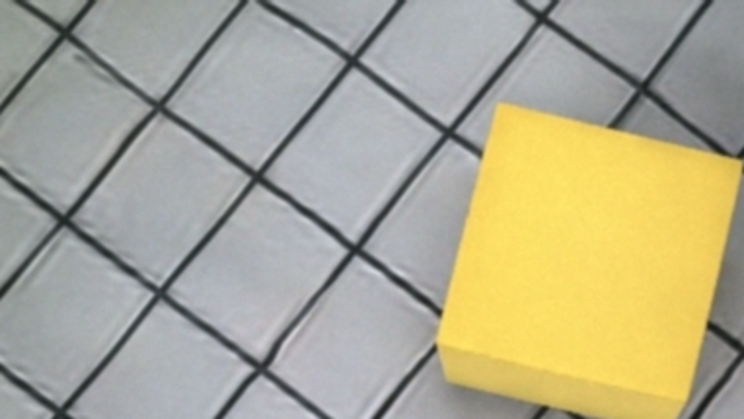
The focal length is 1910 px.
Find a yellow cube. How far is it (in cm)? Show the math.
Location: (604, 291)
Opposite edges: (461, 239), (712, 299)
Apparent size = √((712 − 461)² + (299 − 239)²) = 258 px
Real size ≈ 7.1 cm
Depth = focal length × real size / apparent size = 1910 × 7.1 / 258 = 52.6 cm
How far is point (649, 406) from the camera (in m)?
0.54
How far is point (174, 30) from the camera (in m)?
0.60
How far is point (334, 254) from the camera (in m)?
0.59
